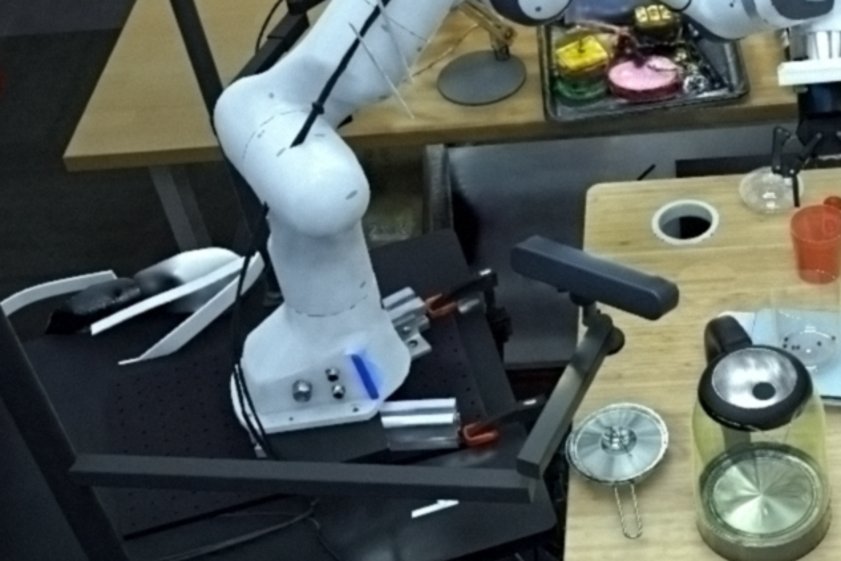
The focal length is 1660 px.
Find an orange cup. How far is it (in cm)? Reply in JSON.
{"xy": [823, 226], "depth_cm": 219.7}
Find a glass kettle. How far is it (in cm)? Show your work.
Pixel: (764, 419)
Opposite edges: (692, 444), (826, 436)
Span in the image = √((826 - 692)² + (444 - 436)²) = 134 px
Real span ≈ 14.5 cm
Distance = focal length × real span / span in the image = 1660 × 14.5 / 134 = 179.6 cm
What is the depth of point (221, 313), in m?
2.20
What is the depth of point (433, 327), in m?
2.19
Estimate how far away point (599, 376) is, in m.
2.11
